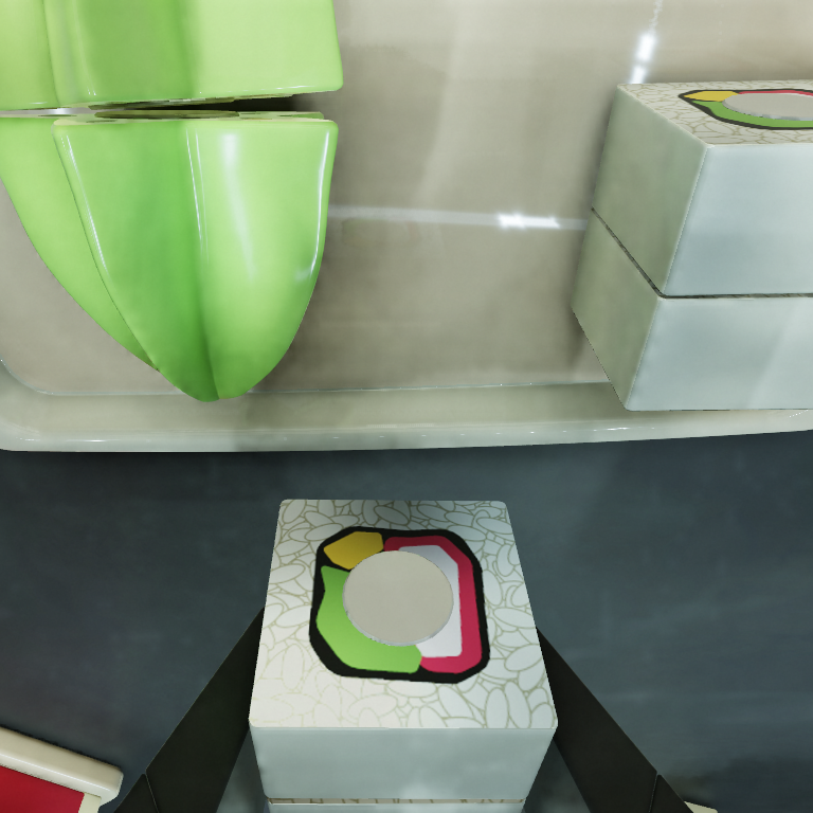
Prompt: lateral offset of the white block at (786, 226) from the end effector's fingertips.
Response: 2.0in right or so.

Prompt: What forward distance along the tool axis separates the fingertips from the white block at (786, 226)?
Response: The white block at (786, 226): 0.6in.

